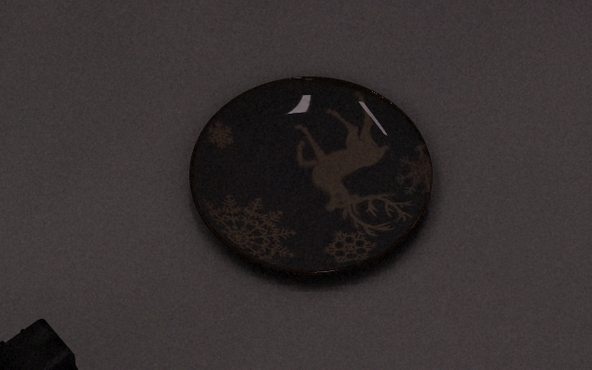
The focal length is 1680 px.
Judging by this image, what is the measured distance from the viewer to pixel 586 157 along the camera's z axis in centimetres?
153.0

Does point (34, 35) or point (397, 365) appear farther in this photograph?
point (34, 35)

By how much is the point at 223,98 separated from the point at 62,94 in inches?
5.87

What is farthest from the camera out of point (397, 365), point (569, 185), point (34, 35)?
point (34, 35)

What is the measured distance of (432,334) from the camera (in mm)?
1422

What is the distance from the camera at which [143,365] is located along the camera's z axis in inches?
55.28

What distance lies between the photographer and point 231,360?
4.617 ft

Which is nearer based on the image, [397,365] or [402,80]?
[397,365]

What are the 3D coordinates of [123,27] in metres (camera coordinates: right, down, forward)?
(-0.165, -0.151, 1.618)

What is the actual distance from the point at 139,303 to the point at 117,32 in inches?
12.03

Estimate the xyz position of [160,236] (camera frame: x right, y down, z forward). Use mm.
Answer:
(-119, 45, 1479)

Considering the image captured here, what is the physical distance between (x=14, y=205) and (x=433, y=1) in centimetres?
45.3

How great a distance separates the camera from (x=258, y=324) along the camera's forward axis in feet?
4.683

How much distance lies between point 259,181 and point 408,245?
14.7cm

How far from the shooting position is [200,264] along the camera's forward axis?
4.798 ft

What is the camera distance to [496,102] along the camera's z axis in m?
1.566

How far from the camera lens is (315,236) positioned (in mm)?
1472
